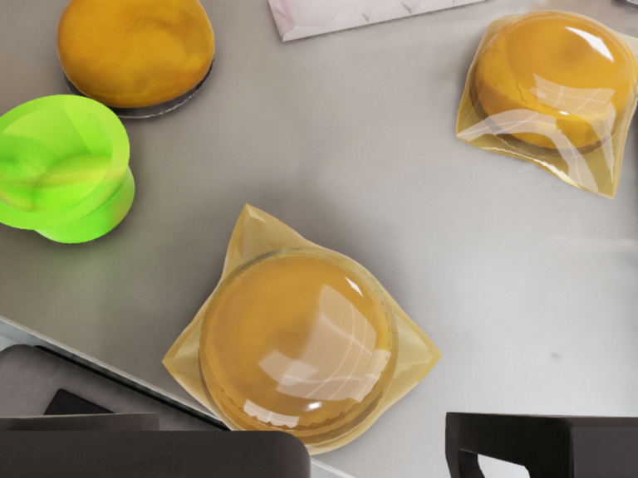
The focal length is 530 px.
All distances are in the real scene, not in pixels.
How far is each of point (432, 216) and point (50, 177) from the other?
20.0 cm

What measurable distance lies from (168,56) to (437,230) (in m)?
0.16

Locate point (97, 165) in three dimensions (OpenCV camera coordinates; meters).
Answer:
(-0.117, -0.039, 0.278)

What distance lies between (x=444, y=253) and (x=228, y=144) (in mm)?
129

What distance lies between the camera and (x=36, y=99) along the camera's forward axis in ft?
0.82

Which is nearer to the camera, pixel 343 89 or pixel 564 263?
pixel 564 263

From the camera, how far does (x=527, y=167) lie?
0.28 m

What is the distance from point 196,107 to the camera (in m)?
0.30

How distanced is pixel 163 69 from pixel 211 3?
86 millimetres

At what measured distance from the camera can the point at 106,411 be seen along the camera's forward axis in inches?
30.65

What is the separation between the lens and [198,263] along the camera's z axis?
0.26 m

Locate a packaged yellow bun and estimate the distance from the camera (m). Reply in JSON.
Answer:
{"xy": [290, 322], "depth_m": 0.208}

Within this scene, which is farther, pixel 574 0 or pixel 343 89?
pixel 574 0

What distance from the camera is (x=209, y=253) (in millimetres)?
262

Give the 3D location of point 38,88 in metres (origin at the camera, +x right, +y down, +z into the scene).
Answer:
(-0.161, -0.087, 0.303)

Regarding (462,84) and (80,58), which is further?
(462,84)

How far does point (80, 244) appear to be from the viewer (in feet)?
0.86

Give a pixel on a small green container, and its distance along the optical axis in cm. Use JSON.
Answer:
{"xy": [61, 187], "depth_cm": 27.2}

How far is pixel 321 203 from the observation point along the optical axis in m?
0.27
